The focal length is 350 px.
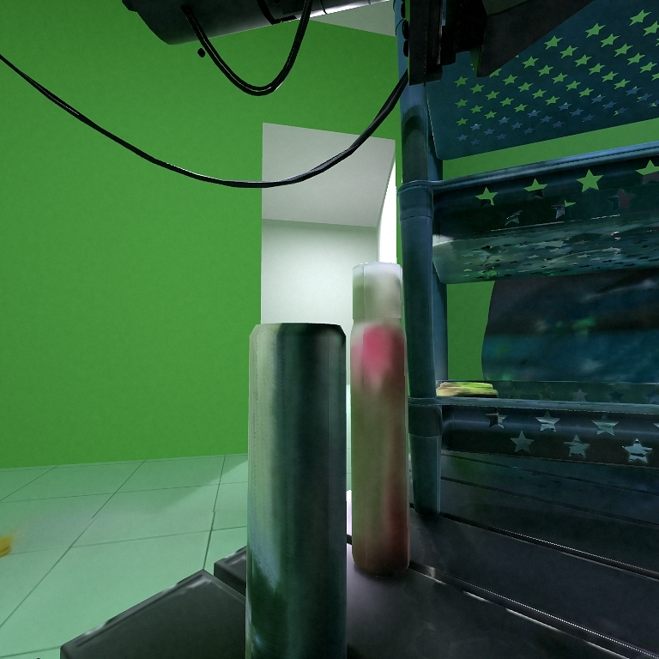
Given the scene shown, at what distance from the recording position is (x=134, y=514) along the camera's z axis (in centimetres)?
132.5

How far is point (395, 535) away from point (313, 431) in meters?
0.098

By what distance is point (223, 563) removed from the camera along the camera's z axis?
0.180 meters

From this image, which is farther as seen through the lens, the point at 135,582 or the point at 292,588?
the point at 135,582

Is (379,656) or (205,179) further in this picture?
(205,179)

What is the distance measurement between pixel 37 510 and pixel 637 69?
6.463 feet

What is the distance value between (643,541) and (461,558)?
0.112 m

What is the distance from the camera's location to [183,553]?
107.4 centimetres

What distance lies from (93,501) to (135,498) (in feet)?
0.519

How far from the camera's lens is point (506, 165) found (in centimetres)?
162.1

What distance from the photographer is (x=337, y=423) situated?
0.113m

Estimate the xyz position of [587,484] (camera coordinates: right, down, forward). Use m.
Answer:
(0.209, 0.126, 0.284)

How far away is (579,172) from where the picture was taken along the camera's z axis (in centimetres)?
21.6

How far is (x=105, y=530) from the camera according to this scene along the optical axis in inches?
47.51

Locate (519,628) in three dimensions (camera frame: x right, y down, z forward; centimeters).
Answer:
(7.5, 11.8, 13.8)

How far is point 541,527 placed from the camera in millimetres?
216

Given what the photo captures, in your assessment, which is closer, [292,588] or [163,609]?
[292,588]
